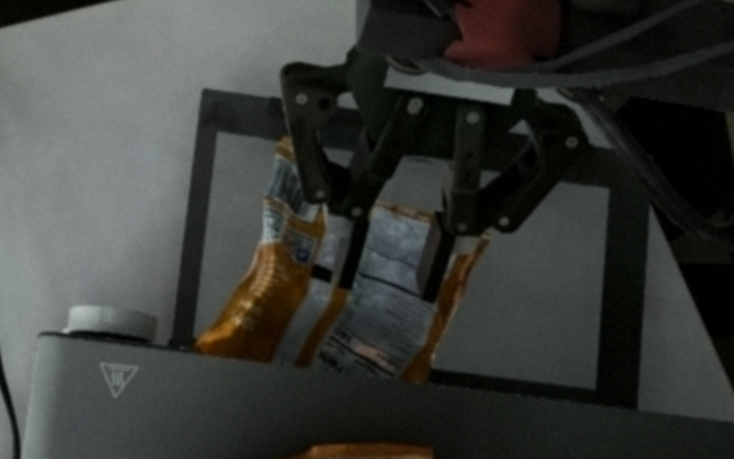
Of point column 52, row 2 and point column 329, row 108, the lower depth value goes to point column 329, row 108.
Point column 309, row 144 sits 59.3 centimetres from the camera.
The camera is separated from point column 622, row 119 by 117.4 centimetres.
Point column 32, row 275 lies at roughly 78.9 centimetres from the camera.
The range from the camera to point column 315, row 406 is 59.6 centimetres.
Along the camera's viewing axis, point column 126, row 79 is 84.2 centimetres out.
